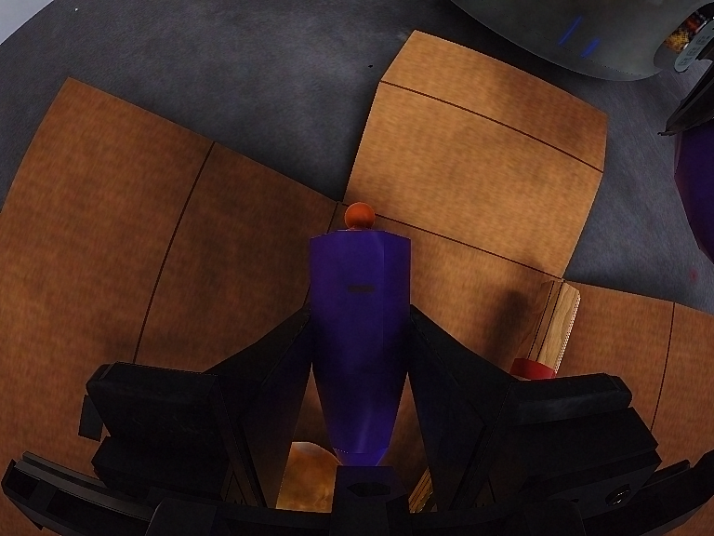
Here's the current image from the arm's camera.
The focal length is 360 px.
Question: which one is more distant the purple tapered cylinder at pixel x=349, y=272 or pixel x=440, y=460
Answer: the purple tapered cylinder at pixel x=349, y=272

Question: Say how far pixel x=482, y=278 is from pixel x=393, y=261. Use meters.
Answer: 0.076 meters

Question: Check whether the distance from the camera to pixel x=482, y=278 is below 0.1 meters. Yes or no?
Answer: no

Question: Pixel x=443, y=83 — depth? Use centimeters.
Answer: 14.9 centimeters

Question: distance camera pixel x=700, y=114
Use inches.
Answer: 2.6 inches

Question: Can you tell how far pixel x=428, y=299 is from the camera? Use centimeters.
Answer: 16.7 centimeters

